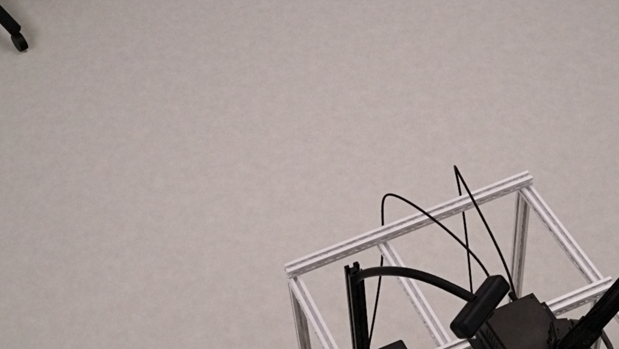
Compute the depth of pixel 568,140 in camera coordinates. (in m)

2.84 m

What depth would a depth sensor at the camera report for pixel 505,272? (in m)

2.58 m

How far from the camera would you say pixel 617,248 is? (in m)

2.59 m

Judge whether pixel 286,339 lies more than 2 m away from the camera.

yep

how far away is pixel 121,225 from the camera in this shot
(in m)

2.78 m

Estimate the distance between the camera and pixel 554,139. (in m)

2.85 m

